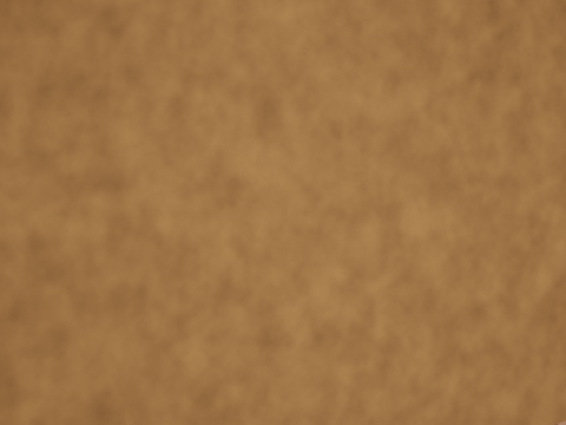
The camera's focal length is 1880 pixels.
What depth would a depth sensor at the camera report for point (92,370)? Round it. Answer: 11 in
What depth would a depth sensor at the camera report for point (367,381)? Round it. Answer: 12 in
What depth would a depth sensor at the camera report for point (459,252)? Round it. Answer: 13 in
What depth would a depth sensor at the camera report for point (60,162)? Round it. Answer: 11 in
